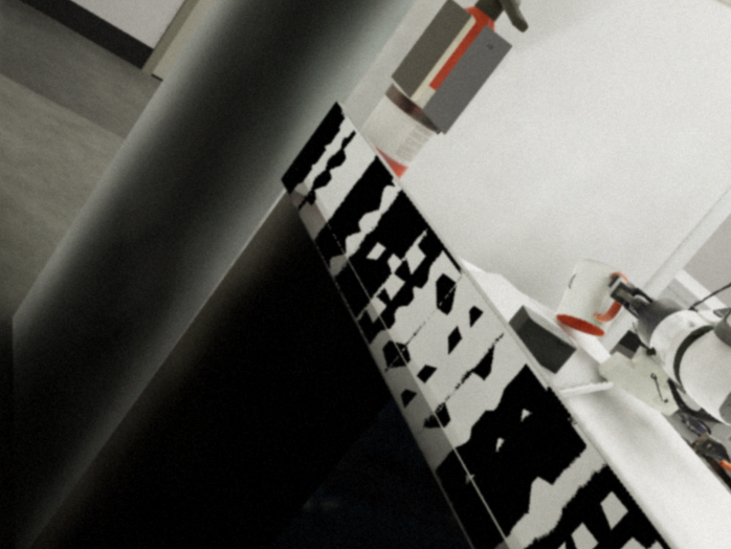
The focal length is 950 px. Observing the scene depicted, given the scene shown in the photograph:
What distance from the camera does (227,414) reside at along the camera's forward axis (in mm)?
1173

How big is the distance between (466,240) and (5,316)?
1214 millimetres

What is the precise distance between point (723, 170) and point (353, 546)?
969 mm

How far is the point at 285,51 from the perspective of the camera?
5.117 feet

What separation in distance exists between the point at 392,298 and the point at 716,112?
0.816 metres

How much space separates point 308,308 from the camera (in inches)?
44.27

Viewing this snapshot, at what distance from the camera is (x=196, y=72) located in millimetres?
1865

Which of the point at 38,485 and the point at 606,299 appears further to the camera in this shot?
the point at 38,485

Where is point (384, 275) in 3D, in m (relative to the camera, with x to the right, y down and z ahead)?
(0.020, 0.001, 1.004)

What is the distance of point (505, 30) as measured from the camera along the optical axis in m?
1.345

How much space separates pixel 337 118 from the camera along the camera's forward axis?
48.37 inches

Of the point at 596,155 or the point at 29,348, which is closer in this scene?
the point at 596,155

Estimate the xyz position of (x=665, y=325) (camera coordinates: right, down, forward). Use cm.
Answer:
(39.4, 6.7, 125.0)

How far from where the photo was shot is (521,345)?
81.0 cm

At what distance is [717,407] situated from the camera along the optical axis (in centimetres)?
113.3

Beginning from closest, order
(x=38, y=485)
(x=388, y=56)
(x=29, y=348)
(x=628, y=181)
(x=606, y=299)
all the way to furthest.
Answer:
(x=388, y=56) → (x=606, y=299) → (x=628, y=181) → (x=38, y=485) → (x=29, y=348)

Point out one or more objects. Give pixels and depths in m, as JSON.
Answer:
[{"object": "white mug", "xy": [585, 299], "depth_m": 1.457}]

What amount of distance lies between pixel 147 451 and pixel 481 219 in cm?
61.7
